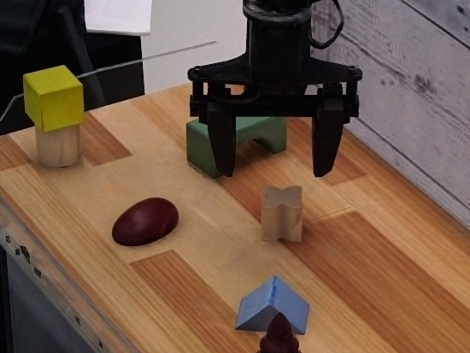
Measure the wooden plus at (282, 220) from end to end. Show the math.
Real size ≈ 2.9 cm
Edges: (282, 189), (282, 237)
Size in the image = 237 - 189 = 48 px
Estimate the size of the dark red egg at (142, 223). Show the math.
Real size ≈ 4.5 cm
Edges: (112, 238), (176, 207)
Size in the image = √((176 - 112)² + (238 - 207)²) = 71 px
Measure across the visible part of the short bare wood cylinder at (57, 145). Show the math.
Real size ≈ 2.9 cm
Edges: (36, 146), (81, 145)
Size in the image = √((81 - 36)² + (146 - 145)²) = 45 px
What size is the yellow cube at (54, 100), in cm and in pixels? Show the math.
Real size ≈ 4.0 cm
Edges: (46, 69), (61, 128)
Size in the image = √((61 - 46)² + (128 - 69)²) = 61 px
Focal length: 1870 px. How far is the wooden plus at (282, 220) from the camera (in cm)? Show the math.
Depth = focal length × real size / size in the image = 1870 × 2.9 / 48 = 113.0 cm
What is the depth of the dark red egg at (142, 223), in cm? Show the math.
Depth = focal length × real size / size in the image = 1870 × 4.5 / 71 = 118.5 cm
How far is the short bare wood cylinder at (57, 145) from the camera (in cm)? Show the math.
Depth = focal length × real size / size in the image = 1870 × 2.9 / 45 = 120.5 cm
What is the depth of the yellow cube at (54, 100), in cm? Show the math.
Depth = focal length × real size / size in the image = 1870 × 4.0 / 61 = 122.6 cm
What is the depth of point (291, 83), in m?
1.084
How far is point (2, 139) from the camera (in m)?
1.233
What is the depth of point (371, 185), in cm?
119.9
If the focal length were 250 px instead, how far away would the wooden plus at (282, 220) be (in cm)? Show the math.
Depth = focal length × real size / size in the image = 250 × 2.9 / 48 = 15.1 cm
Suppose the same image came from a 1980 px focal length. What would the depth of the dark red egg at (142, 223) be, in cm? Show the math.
Depth = focal length × real size / size in the image = 1980 × 4.5 / 71 = 125.5 cm
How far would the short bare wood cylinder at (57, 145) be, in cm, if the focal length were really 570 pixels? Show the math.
Depth = focal length × real size / size in the image = 570 × 2.9 / 45 = 36.7 cm
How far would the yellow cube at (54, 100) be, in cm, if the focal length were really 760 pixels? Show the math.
Depth = focal length × real size / size in the image = 760 × 4.0 / 61 = 49.8 cm
